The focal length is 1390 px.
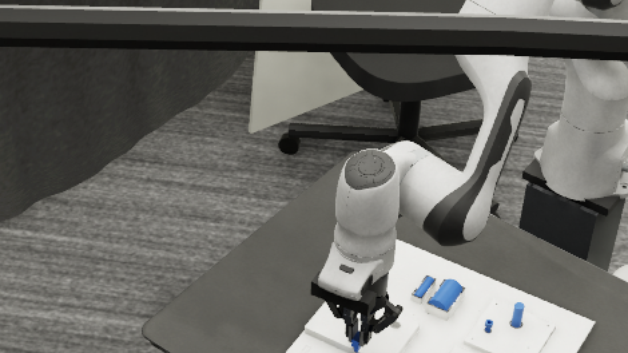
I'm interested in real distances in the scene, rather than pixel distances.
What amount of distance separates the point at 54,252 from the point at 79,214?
0.478ft

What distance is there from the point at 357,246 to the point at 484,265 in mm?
460

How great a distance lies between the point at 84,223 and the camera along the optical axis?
3.472 meters

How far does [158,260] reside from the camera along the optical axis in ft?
11.095

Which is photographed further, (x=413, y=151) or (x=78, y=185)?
(x=78, y=185)

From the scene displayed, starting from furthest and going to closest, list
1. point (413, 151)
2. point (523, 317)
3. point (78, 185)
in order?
point (78, 185) → point (523, 317) → point (413, 151)

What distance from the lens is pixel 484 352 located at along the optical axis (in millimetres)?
2161

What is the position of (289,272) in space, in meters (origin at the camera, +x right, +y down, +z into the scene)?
(-0.041, 0.158, 2.295)

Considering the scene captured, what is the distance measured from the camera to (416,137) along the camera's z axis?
358.0 centimetres

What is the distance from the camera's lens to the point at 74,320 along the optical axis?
3218 mm

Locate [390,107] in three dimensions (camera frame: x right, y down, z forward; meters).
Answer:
(0.205, -0.184, 3.728)

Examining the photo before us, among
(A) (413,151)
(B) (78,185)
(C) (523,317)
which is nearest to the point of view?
(A) (413,151)

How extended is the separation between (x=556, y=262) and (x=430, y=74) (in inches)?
37.32

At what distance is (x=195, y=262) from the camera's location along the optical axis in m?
3.380

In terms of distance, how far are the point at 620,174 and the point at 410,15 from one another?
187.6cm

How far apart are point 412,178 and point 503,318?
0.398m

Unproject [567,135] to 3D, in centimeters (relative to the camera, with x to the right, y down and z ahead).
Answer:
(43.7, -7.0, 240.3)

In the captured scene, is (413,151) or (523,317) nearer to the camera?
(413,151)

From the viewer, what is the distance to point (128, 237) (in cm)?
344.0

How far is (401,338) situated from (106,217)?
1.493 meters

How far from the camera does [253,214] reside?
11.554ft

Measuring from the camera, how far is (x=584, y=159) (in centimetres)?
240.5
